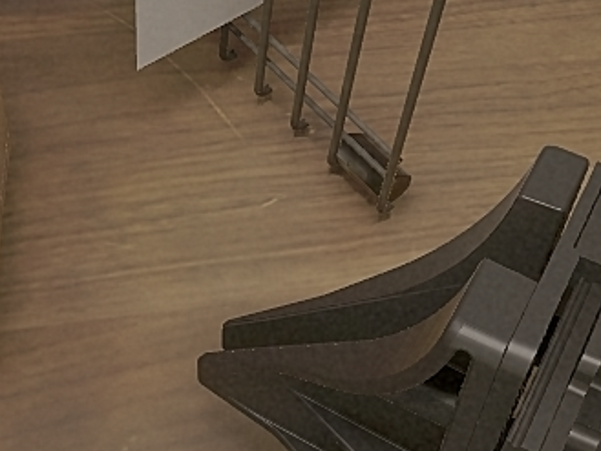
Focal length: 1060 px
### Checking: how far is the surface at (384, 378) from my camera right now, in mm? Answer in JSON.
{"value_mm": 225}

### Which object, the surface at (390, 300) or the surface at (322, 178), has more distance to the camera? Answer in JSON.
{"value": "surface at (322, 178)"}

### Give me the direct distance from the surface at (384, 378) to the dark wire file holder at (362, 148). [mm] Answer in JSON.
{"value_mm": 150}

